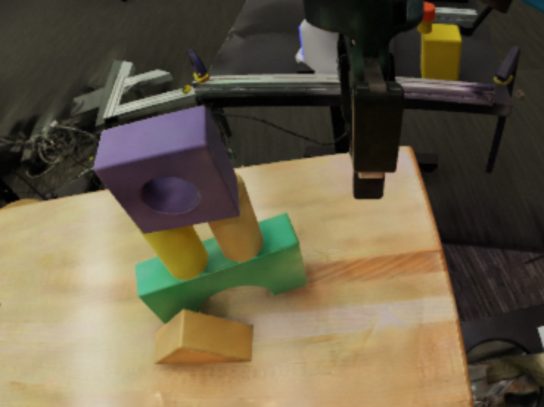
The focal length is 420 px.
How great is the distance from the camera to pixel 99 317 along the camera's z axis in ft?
1.418

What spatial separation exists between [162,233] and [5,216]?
1.460 ft

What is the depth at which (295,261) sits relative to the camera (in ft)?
1.242

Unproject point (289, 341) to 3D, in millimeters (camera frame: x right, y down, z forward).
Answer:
(18, 129, 381)

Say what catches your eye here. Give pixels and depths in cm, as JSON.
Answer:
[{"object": "orange cylinder block", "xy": [238, 239], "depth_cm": 33.2}, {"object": "purple block", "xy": [186, 176], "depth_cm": 25.3}, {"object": "triangle block", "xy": [195, 348], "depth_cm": 34.8}, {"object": "green arch block", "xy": [177, 295], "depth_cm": 36.8}]

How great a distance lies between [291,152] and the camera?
6.235 feet

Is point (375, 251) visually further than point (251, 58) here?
No

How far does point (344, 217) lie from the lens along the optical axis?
1.508 feet

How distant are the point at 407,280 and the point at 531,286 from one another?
1.206 m

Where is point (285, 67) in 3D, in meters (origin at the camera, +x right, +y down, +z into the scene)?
(0.031, -0.285, 0.853)

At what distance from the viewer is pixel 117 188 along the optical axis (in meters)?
0.255

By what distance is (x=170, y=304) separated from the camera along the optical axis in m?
0.376

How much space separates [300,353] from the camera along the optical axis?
371mm

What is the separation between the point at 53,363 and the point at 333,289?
1.043ft

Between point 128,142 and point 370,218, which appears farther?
point 370,218

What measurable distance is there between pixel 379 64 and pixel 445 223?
1430 millimetres

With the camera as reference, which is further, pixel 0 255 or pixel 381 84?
pixel 0 255

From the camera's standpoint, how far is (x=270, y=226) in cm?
37.6
